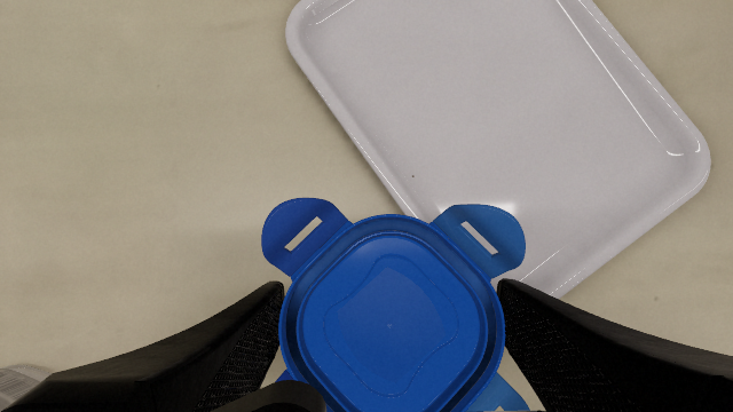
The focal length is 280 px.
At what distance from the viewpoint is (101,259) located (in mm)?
182

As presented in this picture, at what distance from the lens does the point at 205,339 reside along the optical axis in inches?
2.68

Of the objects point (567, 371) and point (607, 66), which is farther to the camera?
point (607, 66)

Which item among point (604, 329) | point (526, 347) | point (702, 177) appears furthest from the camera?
point (702, 177)

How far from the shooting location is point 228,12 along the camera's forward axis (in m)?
0.20

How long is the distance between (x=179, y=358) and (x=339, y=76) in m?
0.18

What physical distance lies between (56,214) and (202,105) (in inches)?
4.69

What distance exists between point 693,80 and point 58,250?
1.493 feet

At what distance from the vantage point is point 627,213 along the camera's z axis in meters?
0.19

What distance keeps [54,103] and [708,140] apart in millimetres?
459

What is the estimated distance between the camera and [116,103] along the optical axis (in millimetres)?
193

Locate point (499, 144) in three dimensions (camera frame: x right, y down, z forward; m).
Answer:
(0.092, -0.042, 0.191)

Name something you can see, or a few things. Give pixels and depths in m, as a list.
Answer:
- blue lid [344, 300]: 0.113 m

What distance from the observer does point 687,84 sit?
7.89 inches

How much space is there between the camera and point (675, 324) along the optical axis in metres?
0.18

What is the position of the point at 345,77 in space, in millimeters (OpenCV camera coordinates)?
(-15, -90, 194)

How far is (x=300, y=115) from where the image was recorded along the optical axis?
19.4 cm

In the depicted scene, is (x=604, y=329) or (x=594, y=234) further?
(x=594, y=234)
